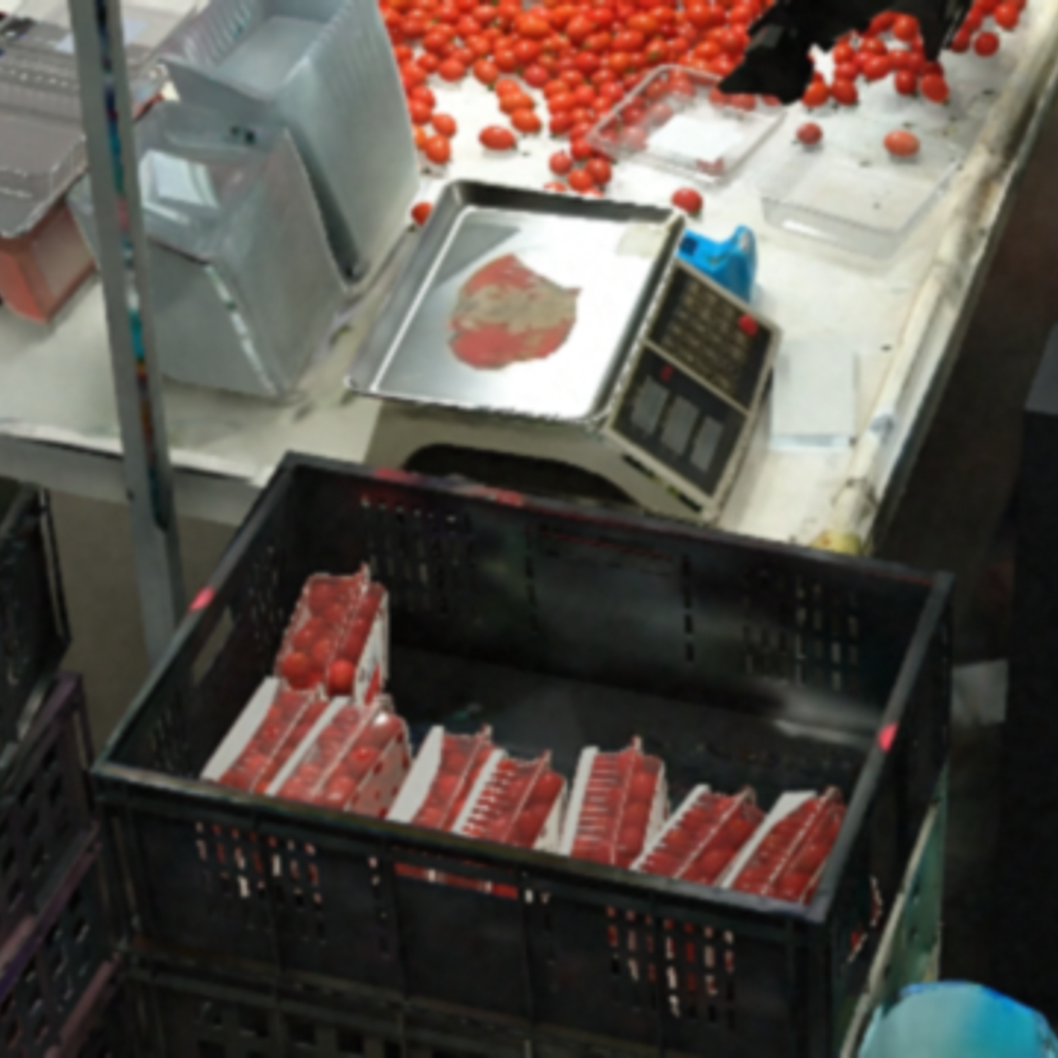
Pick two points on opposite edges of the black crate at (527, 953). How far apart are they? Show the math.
Real size ≈ 64.5 cm
Opposite edges: (138, 693), (918, 837)
Size in the image = sqrt((918 - 138)^2 + (837 - 693)^2) = 793 px
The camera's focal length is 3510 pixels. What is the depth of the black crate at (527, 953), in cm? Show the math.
Distance from the camera = focal length * real size / size in the image = 3510 * 64.5 / 793 = 285.5 cm
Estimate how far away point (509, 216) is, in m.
3.216
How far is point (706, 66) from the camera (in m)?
3.577
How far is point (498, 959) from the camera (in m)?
2.767
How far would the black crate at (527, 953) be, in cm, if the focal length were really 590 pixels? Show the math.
Distance from the camera = focal length * real size / size in the image = 590 * 64.5 / 793 = 48.0 cm
